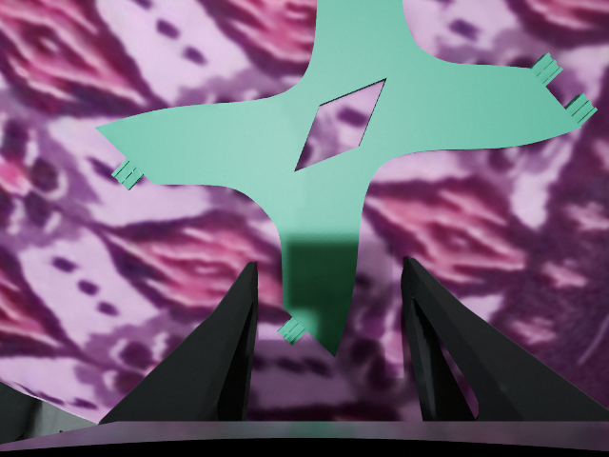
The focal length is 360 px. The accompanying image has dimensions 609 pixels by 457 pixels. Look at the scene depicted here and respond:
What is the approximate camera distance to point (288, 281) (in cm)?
13.9

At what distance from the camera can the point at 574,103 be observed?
13.1 centimetres

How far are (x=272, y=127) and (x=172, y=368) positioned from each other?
8.7 centimetres

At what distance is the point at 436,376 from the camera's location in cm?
11.8

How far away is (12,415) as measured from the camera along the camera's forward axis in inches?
16.02

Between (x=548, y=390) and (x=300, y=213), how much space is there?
0.295 feet

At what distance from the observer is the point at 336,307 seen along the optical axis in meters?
0.141

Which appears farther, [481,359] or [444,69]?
[444,69]

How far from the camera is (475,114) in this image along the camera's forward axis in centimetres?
13.1

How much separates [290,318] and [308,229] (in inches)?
1.45

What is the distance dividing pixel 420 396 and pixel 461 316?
42mm

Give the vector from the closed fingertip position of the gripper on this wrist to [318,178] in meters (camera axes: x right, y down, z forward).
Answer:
(-0.005, -0.035, -0.006)

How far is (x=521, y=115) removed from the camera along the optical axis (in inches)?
5.16

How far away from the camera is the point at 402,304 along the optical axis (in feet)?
0.455

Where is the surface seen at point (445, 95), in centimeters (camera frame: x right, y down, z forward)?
(5.2, -4.8, 13.0)

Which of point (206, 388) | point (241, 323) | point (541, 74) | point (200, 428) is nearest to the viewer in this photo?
point (200, 428)

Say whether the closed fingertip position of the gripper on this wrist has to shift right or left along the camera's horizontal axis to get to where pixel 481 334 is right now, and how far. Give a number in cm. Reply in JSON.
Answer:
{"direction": "right", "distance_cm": 3.5}

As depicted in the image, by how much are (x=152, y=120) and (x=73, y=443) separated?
0.135 m

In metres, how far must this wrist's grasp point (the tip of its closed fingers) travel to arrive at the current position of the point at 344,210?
0.024

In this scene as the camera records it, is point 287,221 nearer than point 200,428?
No

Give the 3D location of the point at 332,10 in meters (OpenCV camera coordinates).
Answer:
(0.010, -0.077, 0.126)

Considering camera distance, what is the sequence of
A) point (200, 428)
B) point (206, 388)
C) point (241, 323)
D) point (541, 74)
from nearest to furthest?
point (200, 428) → point (206, 388) → point (241, 323) → point (541, 74)

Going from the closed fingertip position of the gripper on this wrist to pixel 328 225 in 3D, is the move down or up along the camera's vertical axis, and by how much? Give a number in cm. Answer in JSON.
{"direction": "up", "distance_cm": 1.8}

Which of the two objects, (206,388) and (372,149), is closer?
(206,388)

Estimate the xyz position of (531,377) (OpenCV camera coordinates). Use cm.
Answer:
(4.9, 3.2, 7.7)

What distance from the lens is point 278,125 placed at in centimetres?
13.2

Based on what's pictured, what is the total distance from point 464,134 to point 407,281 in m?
0.058
